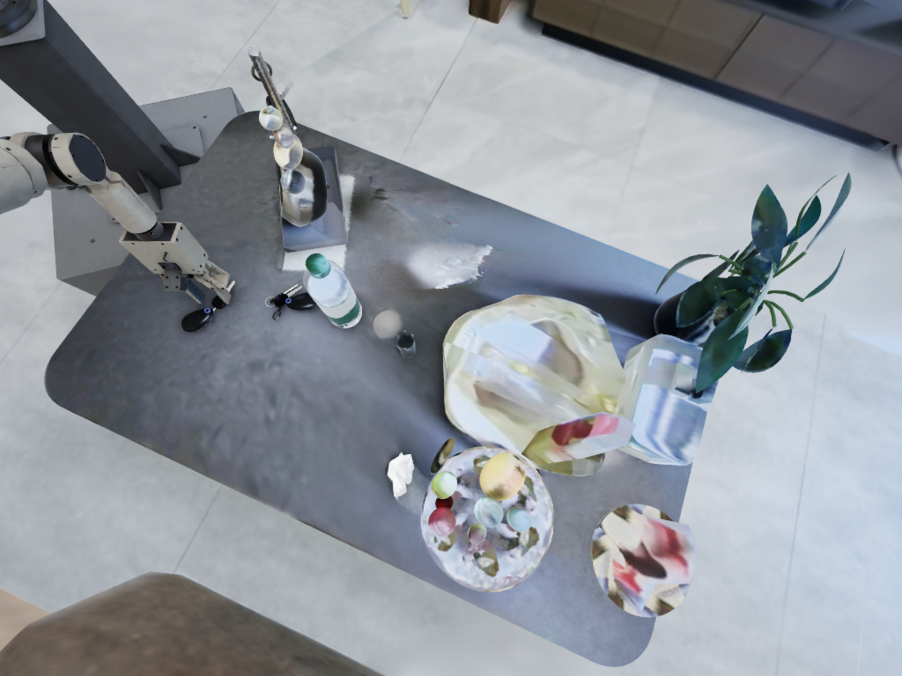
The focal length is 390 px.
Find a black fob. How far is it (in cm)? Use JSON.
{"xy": [200, 317], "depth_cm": 75.7}
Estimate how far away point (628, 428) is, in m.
0.562
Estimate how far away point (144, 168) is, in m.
0.957
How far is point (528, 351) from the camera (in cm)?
70.1
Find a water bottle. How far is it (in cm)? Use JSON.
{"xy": [329, 297], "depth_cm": 61.8}
